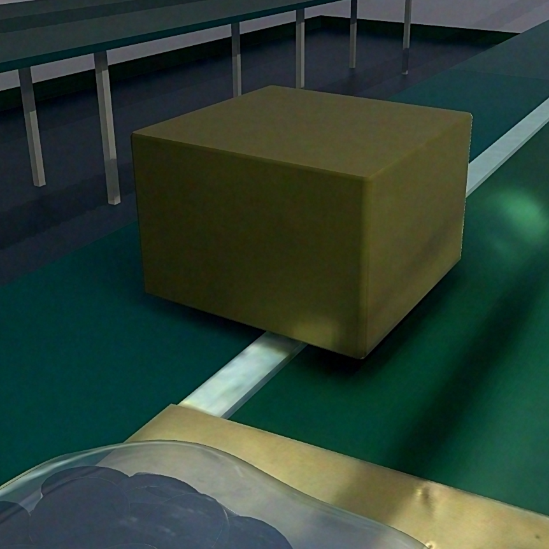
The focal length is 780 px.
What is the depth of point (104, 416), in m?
0.757
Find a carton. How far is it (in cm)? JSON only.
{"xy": [244, 225], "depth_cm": 82.0}
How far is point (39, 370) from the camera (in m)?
0.828
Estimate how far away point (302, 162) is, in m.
0.768
